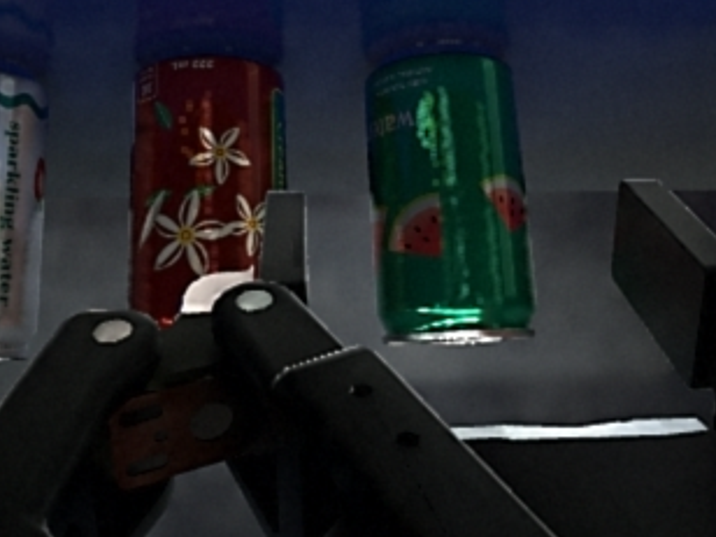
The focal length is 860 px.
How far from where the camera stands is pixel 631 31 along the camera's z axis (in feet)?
0.988

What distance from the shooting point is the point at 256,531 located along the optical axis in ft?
1.749

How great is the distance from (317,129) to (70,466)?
327 millimetres

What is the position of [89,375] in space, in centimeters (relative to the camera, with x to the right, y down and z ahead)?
(-3.2, 1.2, 10.4)

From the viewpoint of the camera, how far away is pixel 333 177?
515mm

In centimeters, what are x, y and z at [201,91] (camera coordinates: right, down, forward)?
(-5.4, -6.2, 28.9)

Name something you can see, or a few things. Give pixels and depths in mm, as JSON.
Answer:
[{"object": "green soda can", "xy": [421, 149], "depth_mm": 294}]

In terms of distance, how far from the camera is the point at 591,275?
585 mm

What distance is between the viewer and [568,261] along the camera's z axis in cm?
58.4

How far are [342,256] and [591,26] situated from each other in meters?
0.291

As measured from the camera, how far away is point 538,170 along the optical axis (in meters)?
0.521

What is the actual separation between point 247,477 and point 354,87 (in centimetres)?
24.9

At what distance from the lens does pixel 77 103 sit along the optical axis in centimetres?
35.2

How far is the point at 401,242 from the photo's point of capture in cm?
29.6
